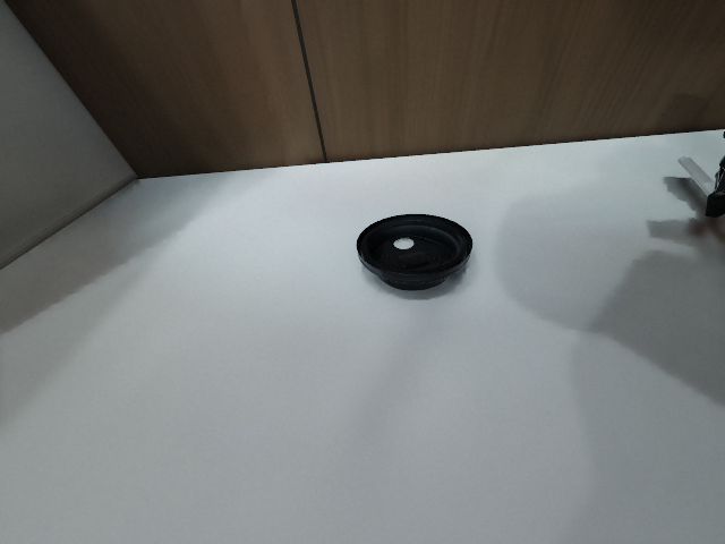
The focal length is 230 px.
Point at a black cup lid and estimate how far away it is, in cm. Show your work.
Location: (451, 253)
Edge pixels: (357, 252), (470, 252)
Apparent size = 470 − 357 = 113 px
Real size ≈ 8.9 cm
Depth = focal length × real size / apparent size = 230 × 8.9 / 113 = 18.1 cm
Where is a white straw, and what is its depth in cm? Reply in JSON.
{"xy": [688, 167], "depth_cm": 23.4}
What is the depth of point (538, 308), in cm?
15.8
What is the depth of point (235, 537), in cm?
9.6
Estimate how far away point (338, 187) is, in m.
0.327
